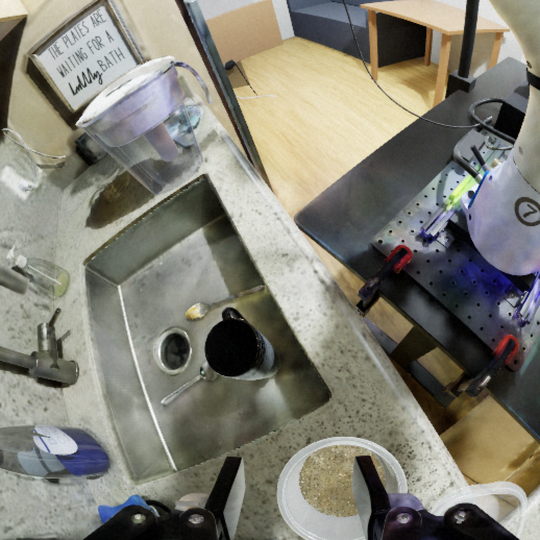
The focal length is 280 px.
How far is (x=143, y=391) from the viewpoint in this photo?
1.867 ft

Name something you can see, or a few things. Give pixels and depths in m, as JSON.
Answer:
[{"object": "pitcher reservoir", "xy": [139, 119], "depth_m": 0.415}, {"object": "dish soap bottle", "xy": [66, 455], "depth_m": 0.288}, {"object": "clear bowl", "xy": [352, 535], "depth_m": 0.201}, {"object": "black mug", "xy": [249, 348], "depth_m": 0.514}, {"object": "water filter pitcher", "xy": [165, 163], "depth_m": 0.528}]

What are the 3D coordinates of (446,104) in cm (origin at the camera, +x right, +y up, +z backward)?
(43.3, 42.4, -51.9)

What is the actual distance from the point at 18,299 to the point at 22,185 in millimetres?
372

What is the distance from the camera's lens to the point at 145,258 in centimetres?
70.5

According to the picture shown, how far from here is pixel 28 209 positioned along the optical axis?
1.970 feet

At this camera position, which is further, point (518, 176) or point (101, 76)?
point (101, 76)

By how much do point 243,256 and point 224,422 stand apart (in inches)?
14.43

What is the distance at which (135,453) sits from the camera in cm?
41.3

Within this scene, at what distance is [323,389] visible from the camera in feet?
1.568

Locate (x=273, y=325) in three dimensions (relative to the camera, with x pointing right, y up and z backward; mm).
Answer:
(7, -112, -558)

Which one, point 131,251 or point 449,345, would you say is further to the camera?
point 131,251

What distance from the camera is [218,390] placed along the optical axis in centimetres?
53.3

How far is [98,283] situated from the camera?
637 millimetres

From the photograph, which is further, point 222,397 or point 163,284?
point 163,284

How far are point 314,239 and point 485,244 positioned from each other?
0.272 m

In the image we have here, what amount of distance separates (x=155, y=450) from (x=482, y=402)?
110.7 cm

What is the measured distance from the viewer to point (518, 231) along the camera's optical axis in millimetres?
237
